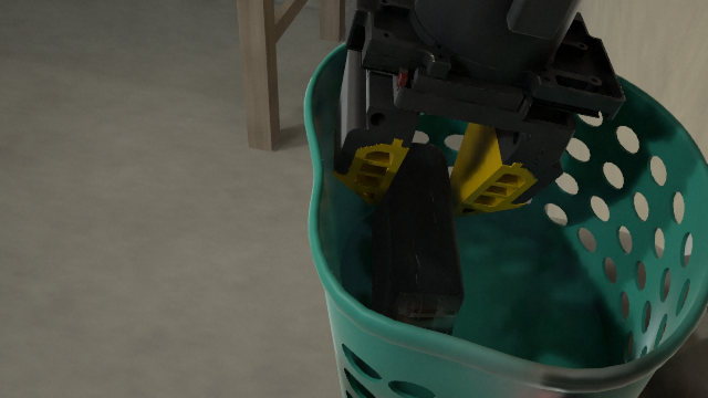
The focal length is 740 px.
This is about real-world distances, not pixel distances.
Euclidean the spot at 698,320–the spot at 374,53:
13.6 centimeters.
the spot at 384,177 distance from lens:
31.5 centimeters.
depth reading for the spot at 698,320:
22.7 centimeters.
